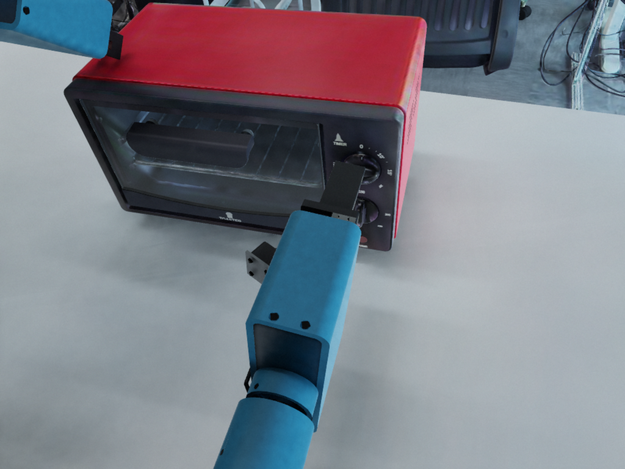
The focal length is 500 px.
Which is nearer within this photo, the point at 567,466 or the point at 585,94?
the point at 567,466

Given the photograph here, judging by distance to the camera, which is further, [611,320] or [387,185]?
[611,320]

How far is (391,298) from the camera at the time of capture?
53.6 centimetres

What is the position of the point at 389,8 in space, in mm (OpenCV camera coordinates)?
(196, -573, 1273)

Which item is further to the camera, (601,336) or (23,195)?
(23,195)

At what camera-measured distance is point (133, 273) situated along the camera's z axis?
58.3 centimetres

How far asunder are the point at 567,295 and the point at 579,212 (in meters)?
0.13

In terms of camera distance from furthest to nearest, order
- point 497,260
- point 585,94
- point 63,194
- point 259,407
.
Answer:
point 585,94 → point 63,194 → point 497,260 → point 259,407

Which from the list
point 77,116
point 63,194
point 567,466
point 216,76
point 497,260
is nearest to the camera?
point 567,466

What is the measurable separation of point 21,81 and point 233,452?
2.867ft

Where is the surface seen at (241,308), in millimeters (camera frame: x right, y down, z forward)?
(-77, 80, 540)

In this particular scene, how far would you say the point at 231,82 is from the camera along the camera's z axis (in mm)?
466

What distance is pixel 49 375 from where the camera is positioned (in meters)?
0.50

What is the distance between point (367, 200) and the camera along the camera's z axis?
49.0cm

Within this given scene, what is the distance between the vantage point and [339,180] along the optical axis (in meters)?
0.37

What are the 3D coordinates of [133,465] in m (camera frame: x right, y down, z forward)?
(-0.157, 0.202, 0.440)

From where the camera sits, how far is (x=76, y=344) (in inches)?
20.68

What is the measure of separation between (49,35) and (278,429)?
1.019ft

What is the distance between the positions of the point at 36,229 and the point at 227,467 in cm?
50.6

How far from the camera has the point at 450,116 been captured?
2.421 feet

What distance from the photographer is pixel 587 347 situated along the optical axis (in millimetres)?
484

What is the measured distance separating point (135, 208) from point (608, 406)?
1.756ft

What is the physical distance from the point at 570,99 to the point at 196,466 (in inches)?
78.62
